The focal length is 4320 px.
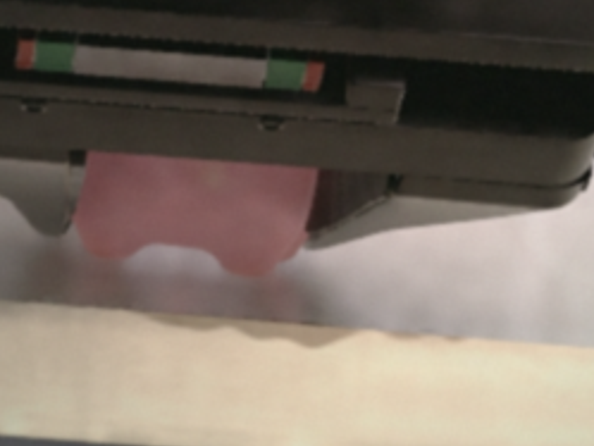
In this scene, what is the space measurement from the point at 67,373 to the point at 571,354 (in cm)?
5.5

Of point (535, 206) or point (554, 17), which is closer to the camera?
point (554, 17)

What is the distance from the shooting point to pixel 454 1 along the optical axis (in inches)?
16.69

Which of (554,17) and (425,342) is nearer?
(554,17)

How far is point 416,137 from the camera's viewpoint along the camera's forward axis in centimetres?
43.8

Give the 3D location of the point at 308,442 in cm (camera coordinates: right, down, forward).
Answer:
(0.1, 2.4, 47.2)

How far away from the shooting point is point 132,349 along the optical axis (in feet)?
1.541

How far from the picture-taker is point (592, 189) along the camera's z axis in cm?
62.4

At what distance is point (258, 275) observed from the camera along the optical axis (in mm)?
496

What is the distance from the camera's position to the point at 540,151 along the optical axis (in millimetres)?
440

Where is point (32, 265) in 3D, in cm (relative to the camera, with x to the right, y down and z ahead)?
(-3.0, 0.5, 49.7)

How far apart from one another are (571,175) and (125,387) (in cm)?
5.8

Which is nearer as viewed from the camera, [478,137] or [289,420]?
[478,137]

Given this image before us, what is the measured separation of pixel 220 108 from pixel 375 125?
16mm

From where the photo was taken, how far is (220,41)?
425mm

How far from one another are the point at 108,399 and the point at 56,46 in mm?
58

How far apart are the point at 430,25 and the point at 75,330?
6.7 centimetres

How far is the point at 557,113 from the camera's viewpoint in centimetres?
43.9

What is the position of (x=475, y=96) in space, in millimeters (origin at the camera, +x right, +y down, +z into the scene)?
(18, -13, 439)

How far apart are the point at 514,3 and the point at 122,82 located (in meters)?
0.040

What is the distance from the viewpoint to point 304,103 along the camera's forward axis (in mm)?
433
